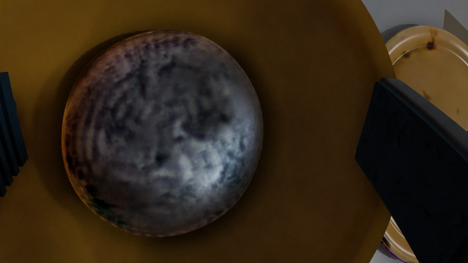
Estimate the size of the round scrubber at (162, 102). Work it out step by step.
Actual span ≈ 7.8 cm
Edges: (162, 29), (162, 236)
Apparent span = 236 - 29 = 207 px
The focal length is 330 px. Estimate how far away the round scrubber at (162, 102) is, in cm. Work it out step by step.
Distance = focal length · actual span / apparent span = 330 · 7.8 / 207 = 12.4 cm
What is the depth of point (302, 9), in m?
0.10
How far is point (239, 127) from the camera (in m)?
0.12
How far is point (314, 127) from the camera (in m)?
0.12
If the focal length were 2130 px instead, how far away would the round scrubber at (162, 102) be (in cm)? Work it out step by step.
Distance = focal length · actual span / apparent span = 2130 · 7.8 / 207 = 80.3 cm
